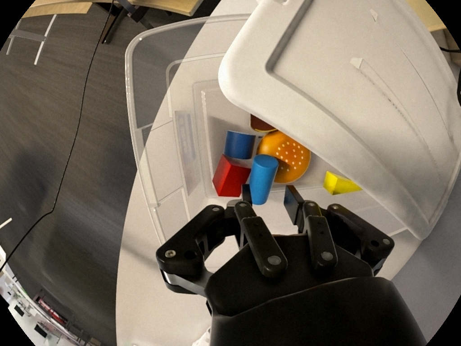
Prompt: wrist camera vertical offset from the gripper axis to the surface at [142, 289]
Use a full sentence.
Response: The gripper's vertical error to the surface at [142, 289], expressed in its own frame, is 293 mm down.

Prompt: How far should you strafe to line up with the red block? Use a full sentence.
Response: The lateral shift required before the jaws line up with the red block is 29 mm left.

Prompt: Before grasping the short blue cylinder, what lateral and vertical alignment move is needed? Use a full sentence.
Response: The lateral and vertical move bringing the gripper in line with the short blue cylinder is 30 mm left and 40 mm up.

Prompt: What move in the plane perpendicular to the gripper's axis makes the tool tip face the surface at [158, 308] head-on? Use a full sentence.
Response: Lining up the fingers on the surface at [158, 308] means moving them 229 mm left and 382 mm down.

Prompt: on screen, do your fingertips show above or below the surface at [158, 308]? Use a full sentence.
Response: The fingertips appear above the surface at [158, 308] in the photo.

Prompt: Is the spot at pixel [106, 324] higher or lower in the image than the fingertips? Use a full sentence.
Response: In the image, the spot at pixel [106, 324] appears lower than the fingertips.

